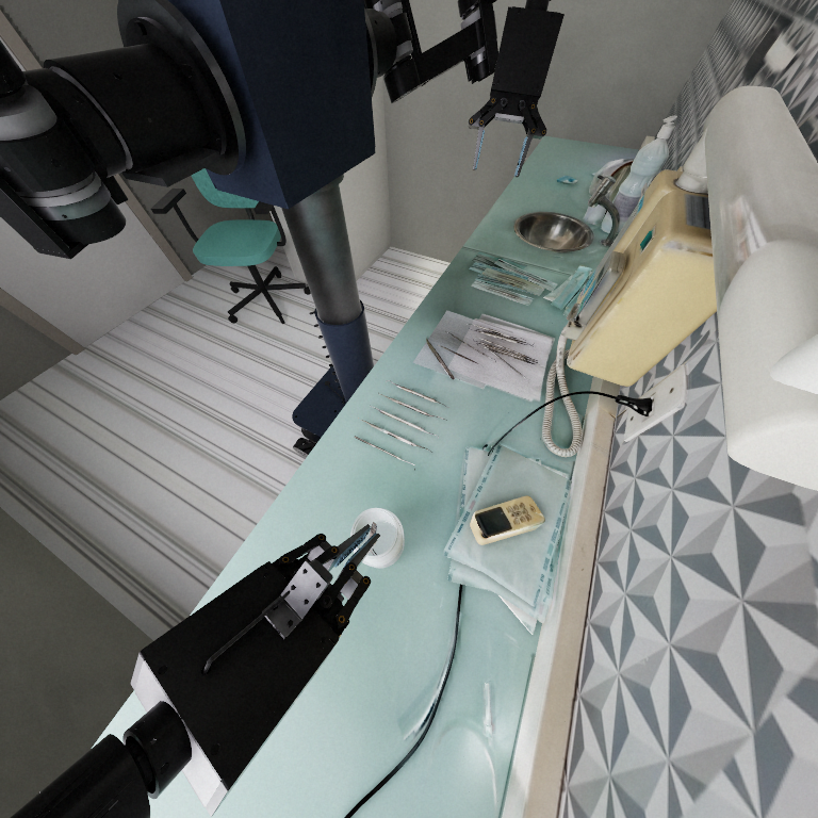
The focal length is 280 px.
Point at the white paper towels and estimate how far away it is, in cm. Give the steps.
Pixel: (513, 383)
Edges: (429, 337), (545, 367)
Apparent size = √((545 − 429)² + (367 − 337)²) = 120 px
Real size ≈ 30.5 cm
Distance from the camera = focal length × real size ÷ apparent size = 280 × 30.5 ÷ 120 = 71.2 cm
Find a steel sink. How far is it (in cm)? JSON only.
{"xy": [533, 231], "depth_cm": 115.3}
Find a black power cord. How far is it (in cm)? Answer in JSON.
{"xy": [459, 600], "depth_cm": 44.1}
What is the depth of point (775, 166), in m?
0.249
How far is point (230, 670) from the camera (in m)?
0.184
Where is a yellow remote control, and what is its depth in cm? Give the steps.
Pixel: (507, 521)
Edges: (471, 530), (539, 509)
Apparent size = √((539 − 471)² + (530 − 509)²) = 71 px
Real size ≈ 12.2 cm
Distance from the camera = focal length × real size ÷ apparent size = 280 × 12.2 ÷ 71 = 48.1 cm
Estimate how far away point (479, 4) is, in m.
0.655
